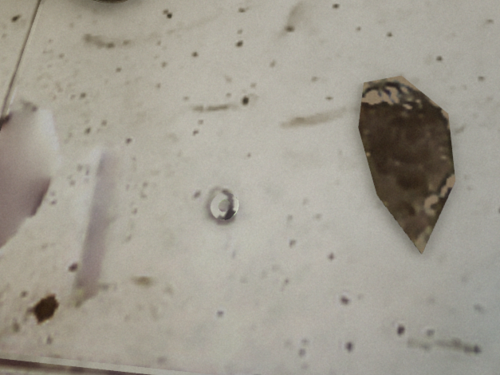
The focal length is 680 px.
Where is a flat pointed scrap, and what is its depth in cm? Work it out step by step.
Pixel: (411, 180)
Edge pixels: (370, 172), (452, 157)
Size in pixels = √((452 - 370)² + (172 - 157)²) = 83 px
Real size ≈ 4.6 cm
Depth = focal length · real size / size in pixels = 680 · 4.6 / 83 = 37.7 cm
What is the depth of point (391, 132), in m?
0.384
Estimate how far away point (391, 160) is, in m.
0.376
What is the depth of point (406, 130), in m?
0.384
